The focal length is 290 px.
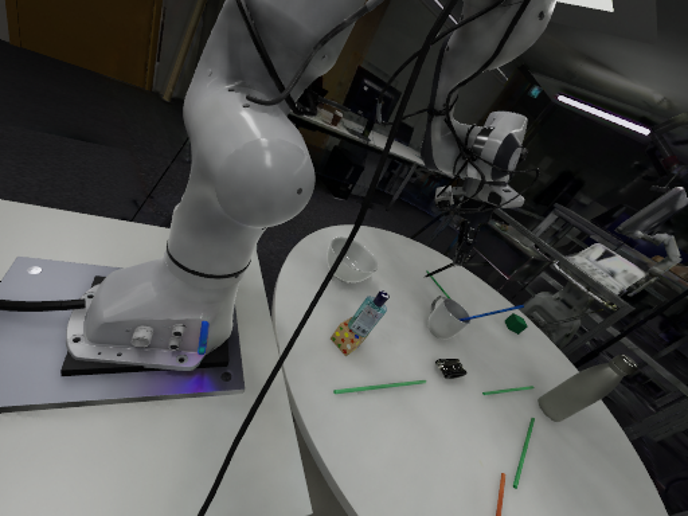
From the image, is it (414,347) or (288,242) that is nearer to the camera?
(414,347)

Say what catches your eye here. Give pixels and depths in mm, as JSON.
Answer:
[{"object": "teal bottle", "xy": [364, 325], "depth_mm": 599}, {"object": "white mug", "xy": [445, 323], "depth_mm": 796}, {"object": "wooden cube", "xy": [346, 340], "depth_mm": 620}, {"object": "grey bottle", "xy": [562, 406], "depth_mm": 765}]

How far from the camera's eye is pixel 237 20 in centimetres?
25.6

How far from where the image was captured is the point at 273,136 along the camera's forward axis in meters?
0.243

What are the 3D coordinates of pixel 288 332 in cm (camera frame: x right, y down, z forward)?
(-11.7, 15.6, 60.7)

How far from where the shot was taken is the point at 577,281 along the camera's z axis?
213.2 cm

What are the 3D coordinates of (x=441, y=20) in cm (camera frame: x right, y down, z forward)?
(7.4, -18.1, 22.1)

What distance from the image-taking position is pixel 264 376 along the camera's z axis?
20.14 inches

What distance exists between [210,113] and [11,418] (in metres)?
0.415

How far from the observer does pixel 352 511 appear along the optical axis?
42.0cm

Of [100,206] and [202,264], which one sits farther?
[100,206]

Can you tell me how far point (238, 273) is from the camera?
1.334 ft

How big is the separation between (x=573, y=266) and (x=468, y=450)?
1.883 m

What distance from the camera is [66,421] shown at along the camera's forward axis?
35.2 centimetres

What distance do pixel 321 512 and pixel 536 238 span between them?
2.107 metres

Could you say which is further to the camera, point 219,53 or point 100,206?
point 100,206

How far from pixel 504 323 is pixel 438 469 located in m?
0.771

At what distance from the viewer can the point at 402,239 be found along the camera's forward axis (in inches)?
51.49
